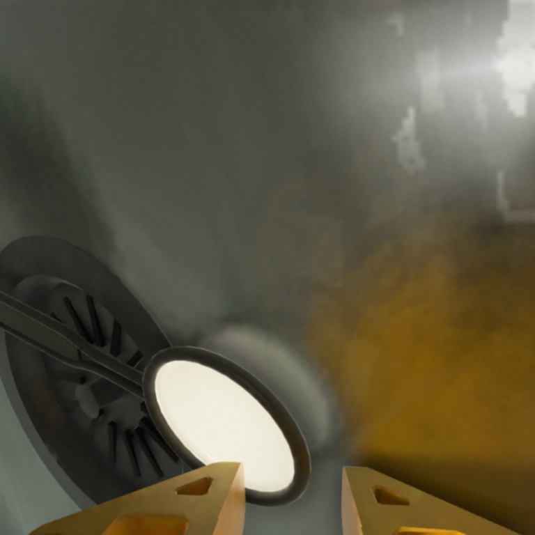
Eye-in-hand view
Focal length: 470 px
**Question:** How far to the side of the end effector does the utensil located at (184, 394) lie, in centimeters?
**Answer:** 2.5 left

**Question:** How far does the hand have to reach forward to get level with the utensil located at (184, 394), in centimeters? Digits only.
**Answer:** 2.1

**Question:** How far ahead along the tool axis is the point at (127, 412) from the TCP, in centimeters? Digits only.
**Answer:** 5.7

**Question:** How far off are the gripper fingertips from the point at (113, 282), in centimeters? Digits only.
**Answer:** 6.5

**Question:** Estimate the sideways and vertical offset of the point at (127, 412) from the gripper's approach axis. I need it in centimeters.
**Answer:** 5.7 left, then 3.4 down

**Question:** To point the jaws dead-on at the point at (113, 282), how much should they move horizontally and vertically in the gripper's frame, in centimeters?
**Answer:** 4.7 left, then 2.4 up

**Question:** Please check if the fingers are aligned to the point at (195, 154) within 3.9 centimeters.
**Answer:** No.

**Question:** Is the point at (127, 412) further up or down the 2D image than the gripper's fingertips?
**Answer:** Up.

